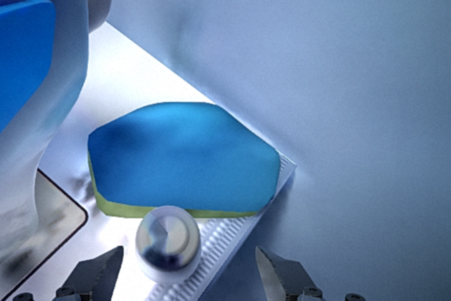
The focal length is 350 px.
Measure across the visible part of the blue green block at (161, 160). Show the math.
Real size ≈ 19.6 cm
Opposite edges: (87, 160), (280, 160)
Size in the image = 280 − 87 = 193 px
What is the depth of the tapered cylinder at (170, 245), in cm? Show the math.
Real size ≈ 4.7 cm
Opposite edges: (135, 245), (201, 245)
Size in the image = 201 − 135 = 66 px
Depth = focal length × real size ÷ size in the image = 350 × 4.7 ÷ 66 = 24.9 cm
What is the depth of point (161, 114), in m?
0.359
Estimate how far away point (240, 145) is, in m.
0.363
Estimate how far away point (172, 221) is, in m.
0.240
